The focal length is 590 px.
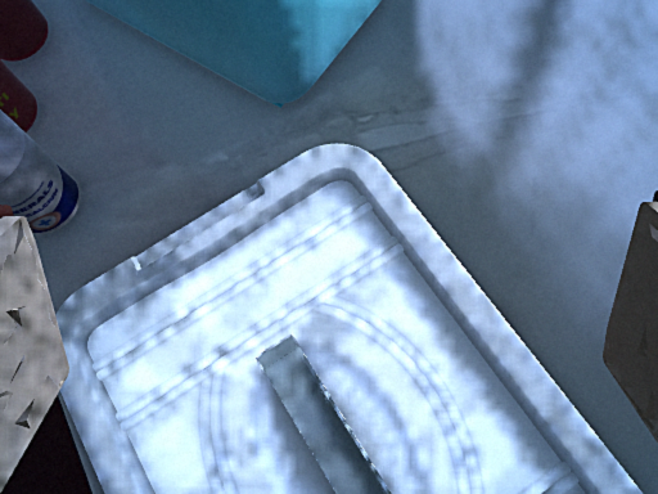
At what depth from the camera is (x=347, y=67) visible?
0.407 meters

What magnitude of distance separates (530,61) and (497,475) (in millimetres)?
264

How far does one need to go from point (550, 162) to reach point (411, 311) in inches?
5.20

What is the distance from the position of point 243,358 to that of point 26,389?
0.891 ft

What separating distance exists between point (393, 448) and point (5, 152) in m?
0.260

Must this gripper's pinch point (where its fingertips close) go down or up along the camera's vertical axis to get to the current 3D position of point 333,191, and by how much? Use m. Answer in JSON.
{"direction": "up", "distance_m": 0.040}

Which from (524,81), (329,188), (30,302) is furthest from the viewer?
(524,81)

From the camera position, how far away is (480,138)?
0.377 m

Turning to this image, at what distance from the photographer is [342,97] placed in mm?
399

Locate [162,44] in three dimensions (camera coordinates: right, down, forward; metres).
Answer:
(-0.122, -0.149, 0.431)

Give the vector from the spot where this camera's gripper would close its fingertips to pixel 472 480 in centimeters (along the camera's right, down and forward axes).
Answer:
(7.1, 11.2, 22.5)

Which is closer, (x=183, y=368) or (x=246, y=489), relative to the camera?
(x=246, y=489)

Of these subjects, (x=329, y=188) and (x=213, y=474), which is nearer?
(x=213, y=474)

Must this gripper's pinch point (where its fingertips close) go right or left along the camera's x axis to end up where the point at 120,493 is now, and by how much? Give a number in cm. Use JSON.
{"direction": "left", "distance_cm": 10.8}

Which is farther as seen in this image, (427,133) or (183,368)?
(427,133)

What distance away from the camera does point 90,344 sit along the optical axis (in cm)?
34.3

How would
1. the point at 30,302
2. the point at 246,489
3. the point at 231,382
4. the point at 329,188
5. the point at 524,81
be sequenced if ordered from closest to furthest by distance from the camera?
the point at 30,302
the point at 246,489
the point at 231,382
the point at 329,188
the point at 524,81

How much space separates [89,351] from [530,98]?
317 millimetres

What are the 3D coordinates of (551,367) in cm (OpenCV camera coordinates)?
(12.2, 6.6, 32.1)

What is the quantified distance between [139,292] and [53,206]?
0.261 feet

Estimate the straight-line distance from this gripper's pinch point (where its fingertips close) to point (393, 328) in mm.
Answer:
264

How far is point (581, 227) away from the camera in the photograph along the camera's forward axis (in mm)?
348

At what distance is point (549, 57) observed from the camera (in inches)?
15.51

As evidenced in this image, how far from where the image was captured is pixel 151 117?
0.409m

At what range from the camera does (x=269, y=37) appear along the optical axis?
1.064 ft

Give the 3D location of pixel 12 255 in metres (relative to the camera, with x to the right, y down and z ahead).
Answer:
(-0.033, 0.001, 0.061)

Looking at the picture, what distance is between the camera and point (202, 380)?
32.8cm
